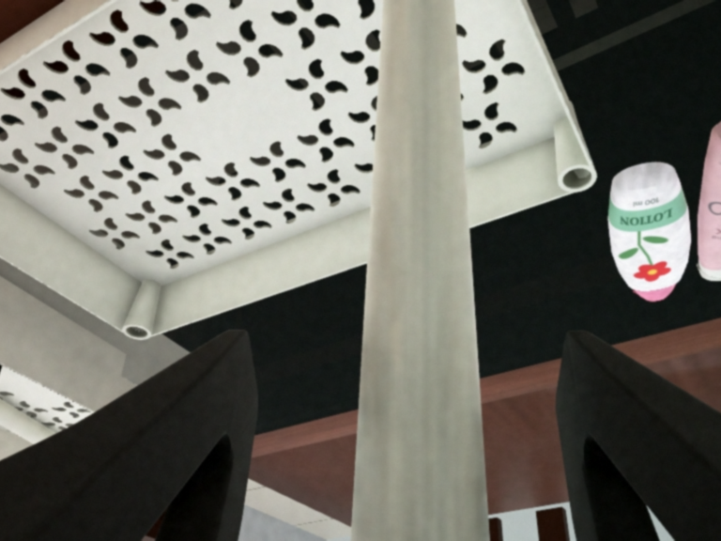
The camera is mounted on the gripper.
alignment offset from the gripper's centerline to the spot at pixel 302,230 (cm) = left: 6.6, down: 13.6
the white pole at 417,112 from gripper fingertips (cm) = 4.5
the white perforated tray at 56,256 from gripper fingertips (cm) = 38.6
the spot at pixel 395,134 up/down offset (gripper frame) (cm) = up: 2.2
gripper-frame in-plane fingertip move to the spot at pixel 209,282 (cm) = left: 13.3, down: 17.7
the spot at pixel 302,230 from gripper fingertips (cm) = 33.3
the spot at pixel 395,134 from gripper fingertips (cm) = 4.1
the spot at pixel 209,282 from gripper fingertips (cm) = 37.2
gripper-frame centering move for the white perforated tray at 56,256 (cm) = left: 22.0, down: 14.7
